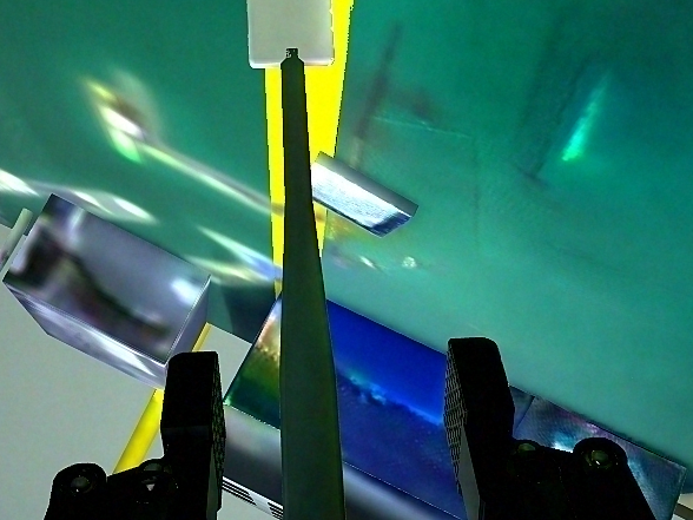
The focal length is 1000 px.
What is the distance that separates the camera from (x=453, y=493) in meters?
0.760

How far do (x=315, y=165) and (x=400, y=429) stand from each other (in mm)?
324

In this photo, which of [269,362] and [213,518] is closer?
[213,518]

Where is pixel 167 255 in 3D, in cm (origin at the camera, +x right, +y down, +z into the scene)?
(-16.3, -0.4, 91.0)

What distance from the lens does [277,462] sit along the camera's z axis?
0.770m

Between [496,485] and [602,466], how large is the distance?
1.5cm

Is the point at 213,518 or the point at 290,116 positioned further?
the point at 290,116

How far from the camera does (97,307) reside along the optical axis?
2.920 ft

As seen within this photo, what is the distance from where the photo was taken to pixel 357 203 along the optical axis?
0.531 meters

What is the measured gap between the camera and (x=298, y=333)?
0.631 ft

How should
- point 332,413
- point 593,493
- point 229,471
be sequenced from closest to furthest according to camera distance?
point 593,493, point 332,413, point 229,471

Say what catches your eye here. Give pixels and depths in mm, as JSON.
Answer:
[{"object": "long thin flat bar", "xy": [279, 24], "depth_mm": 206}, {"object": "box", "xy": [109, 278], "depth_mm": 897}]

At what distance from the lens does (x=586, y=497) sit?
143mm

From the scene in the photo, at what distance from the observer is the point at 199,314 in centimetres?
102.2

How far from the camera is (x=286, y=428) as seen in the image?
18.8 centimetres

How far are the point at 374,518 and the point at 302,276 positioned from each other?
0.601 m

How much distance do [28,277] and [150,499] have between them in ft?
2.580

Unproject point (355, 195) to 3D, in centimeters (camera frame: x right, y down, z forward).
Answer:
(0.5, -3.4, 52.1)
